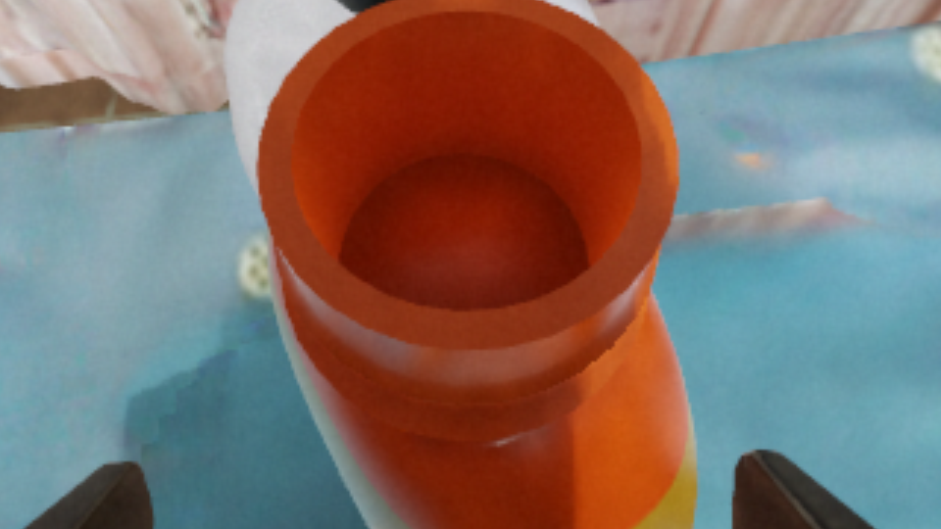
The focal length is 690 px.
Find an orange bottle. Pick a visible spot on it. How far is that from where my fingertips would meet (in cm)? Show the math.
Where the fingertips would meet: at (438, 484), depth ≈ 9.8 cm
Orange bottle: at (469, 127), depth ≈ 5.7 cm
Ahead = object depth - fingertip depth = 5.7 - 9.8 = -4.1 cm
Right of the fingertips ≈ 0.1 cm
Down from the fingertips ≈ -4.8 cm
Total distance = √(ahead² + right² + down²) = √((-4.1)² + 0.1² + (-4.8)²) = 6.3 cm
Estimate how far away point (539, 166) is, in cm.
5.7
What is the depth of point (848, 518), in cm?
7.8
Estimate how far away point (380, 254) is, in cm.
5.6
